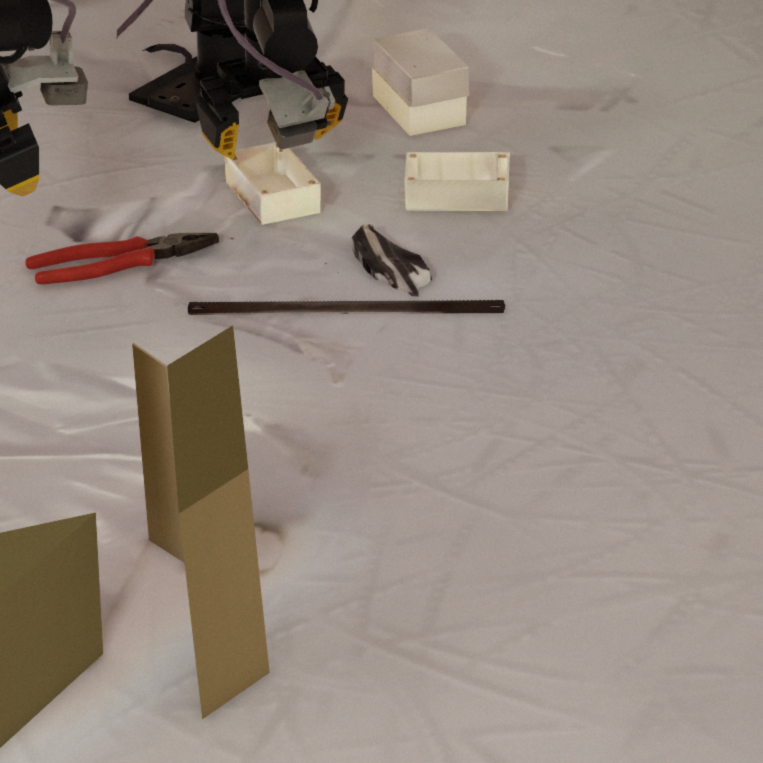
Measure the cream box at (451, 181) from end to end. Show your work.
Real size ≈ 11.0 cm
Edges: (404, 181), (508, 181)
Apparent size = 508 − 404 = 104 px
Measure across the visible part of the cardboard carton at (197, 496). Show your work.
Real size ≈ 33.5 cm
Edges: (183, 355), (219, 707)
Apparent size = √((219 − 183)² + (707 − 355)²) = 354 px
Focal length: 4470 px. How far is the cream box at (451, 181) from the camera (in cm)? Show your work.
Distance = focal length × real size / apparent size = 4470 × 11.0 / 104 = 472.8 cm
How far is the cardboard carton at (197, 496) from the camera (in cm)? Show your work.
Distance = focal length × real size / apparent size = 4470 × 33.5 / 354 = 423.0 cm
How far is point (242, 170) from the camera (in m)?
4.827
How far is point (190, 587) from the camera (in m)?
3.880
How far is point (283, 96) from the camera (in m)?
4.668
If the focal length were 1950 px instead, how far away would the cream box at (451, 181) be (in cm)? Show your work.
Distance = focal length × real size / apparent size = 1950 × 11.0 / 104 = 206.2 cm
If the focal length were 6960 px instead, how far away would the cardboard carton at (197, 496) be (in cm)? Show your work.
Distance = focal length × real size / apparent size = 6960 × 33.5 / 354 = 658.6 cm
